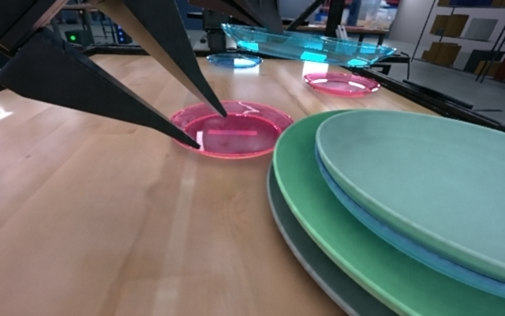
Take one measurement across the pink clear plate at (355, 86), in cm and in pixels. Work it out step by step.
Physical size: about 15.2 cm
Edges: (304, 80), (379, 88)
Size in pixels = sqrt((379 - 304)^2 + (88 - 80)^2) = 75 px
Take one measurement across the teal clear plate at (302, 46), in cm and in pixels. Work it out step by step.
Physical size: about 12.0 cm
Edges: (229, 36), (384, 58)
Size in pixels = sqrt((384 - 229)^2 + (58 - 36)^2) = 157 px
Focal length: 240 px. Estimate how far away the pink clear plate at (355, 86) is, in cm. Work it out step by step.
Distance from the camera = focal length * physical size / size in pixels = 240 * 15.2 / 75 = 48.6 cm
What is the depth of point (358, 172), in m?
0.194
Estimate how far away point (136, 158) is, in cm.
24.4
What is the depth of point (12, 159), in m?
0.231
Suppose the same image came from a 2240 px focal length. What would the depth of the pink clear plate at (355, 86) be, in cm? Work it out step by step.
Distance from the camera = focal length * physical size / size in pixels = 2240 * 15.2 / 75 = 454.0 cm
